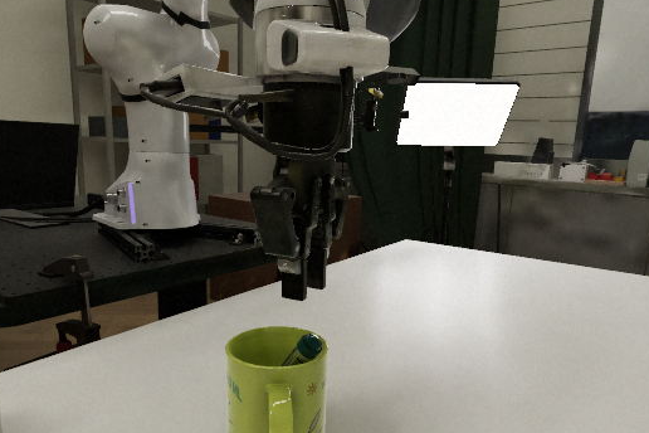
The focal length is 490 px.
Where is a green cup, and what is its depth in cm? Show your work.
Position in the image: (258, 387)
Edge pixels: (226, 402), (325, 402)
Span in pixels = 325 - 226 = 99 px
True span ≈ 8.0 cm
Depth = focal length * true span / span in pixels = 490 * 8.0 / 99 = 39.6 cm
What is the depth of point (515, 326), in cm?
73.6
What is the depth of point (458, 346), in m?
0.655
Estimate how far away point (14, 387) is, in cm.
51.4
